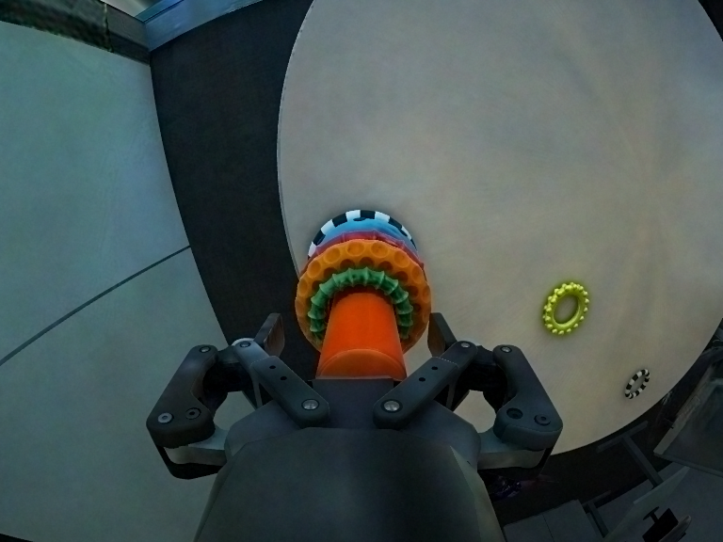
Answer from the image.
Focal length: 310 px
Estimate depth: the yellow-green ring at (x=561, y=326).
12.8 inches
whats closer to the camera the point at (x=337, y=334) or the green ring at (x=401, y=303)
The point at (x=337, y=334)
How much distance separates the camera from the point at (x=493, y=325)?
13.2 inches
